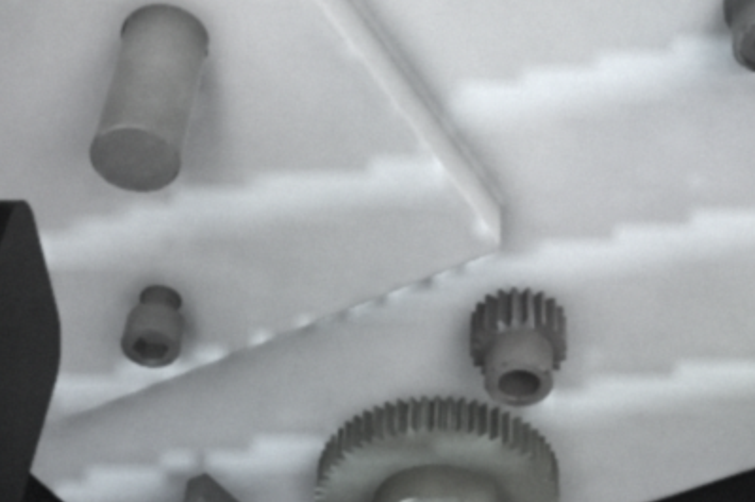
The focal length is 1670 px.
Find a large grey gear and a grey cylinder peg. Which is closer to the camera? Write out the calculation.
Large grey gear: at (470, 478), depth ≈ 41.7 cm
Grey cylinder peg: at (165, 57), depth ≈ 30.9 cm
Compare the depths: 30.9 < 41.7
Answer: grey cylinder peg
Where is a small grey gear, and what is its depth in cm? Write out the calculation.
Position in the image: (521, 370)
Edge pixels: (519, 294), (519, 407)
Apparent span = 407 − 294 = 113 px
True span ≈ 2.6 cm
Depth = focal length × true span ÷ apparent span = 1670 × 2.6 ÷ 113 = 38.4 cm
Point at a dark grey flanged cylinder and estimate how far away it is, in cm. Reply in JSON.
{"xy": [750, 23], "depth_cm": 32.3}
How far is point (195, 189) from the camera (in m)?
0.351
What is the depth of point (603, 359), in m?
0.407
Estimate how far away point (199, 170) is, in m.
0.348
